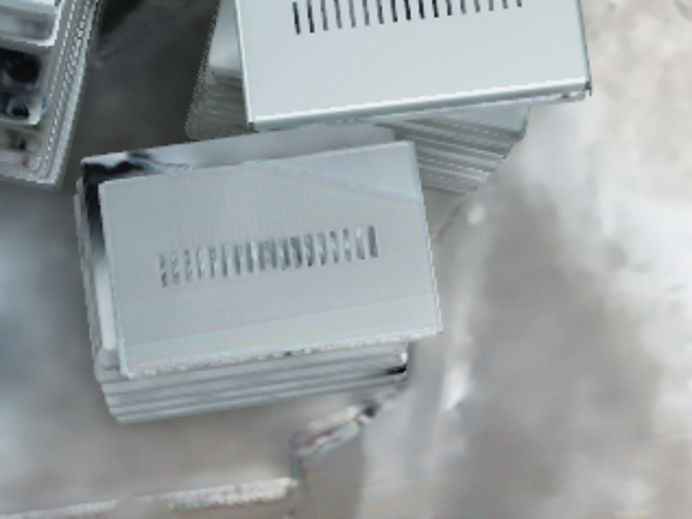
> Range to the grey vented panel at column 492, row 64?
0.983 meters.
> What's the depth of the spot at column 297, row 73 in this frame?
0.983 meters.
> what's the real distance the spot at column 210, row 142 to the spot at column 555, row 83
0.193 meters.
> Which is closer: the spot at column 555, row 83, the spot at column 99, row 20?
The spot at column 555, row 83.
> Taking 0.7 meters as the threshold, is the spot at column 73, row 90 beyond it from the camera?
Yes.
